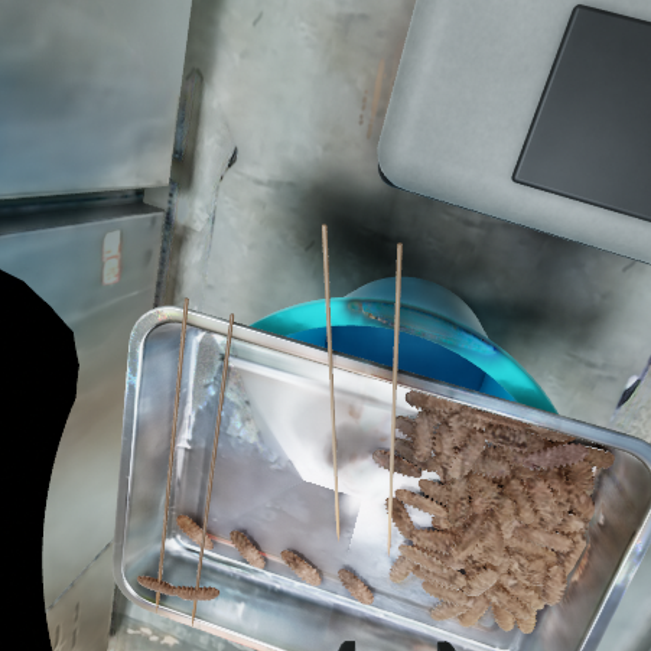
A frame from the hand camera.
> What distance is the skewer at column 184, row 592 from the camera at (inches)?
About 16.1 inches
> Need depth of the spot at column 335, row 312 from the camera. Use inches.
About 13.7 inches
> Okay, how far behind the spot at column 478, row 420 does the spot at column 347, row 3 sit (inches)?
About 8.9 inches
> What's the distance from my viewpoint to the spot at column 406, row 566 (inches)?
About 15.5 inches
